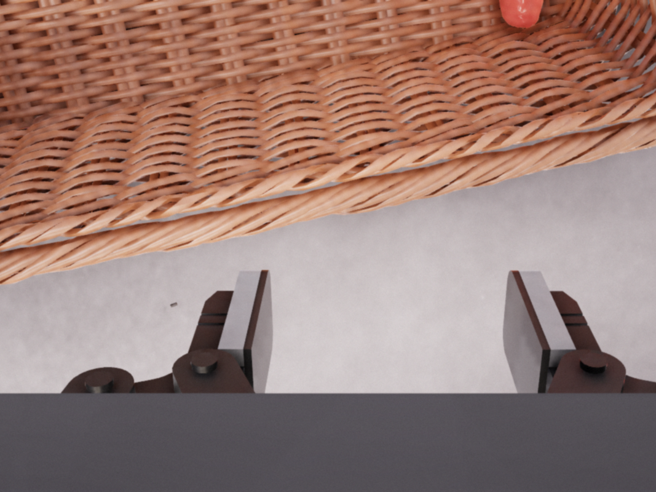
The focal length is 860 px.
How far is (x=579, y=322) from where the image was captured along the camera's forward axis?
18.4 cm

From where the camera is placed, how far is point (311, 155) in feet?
0.885

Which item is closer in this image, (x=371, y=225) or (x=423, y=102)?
(x=423, y=102)

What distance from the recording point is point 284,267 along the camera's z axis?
33.3cm

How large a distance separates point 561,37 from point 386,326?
0.425 ft

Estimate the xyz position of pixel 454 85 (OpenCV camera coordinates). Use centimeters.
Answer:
(4.2, -5.4, 28.7)

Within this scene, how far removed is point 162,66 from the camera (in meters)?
0.292

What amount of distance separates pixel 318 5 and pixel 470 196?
94mm

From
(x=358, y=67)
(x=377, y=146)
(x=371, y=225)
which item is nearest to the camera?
(x=377, y=146)

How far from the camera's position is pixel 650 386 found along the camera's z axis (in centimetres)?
16.3

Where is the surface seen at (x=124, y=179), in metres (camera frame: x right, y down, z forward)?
(-0.063, -0.021, 0.271)

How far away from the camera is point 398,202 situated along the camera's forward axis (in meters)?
0.268

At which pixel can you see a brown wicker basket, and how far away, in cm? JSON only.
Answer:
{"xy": [77, 116], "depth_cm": 29.3}

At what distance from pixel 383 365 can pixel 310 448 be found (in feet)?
1.038

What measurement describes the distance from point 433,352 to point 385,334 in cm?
2.2

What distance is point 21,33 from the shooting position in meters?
0.284

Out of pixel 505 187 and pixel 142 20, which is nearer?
pixel 142 20

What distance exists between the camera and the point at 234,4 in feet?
0.953
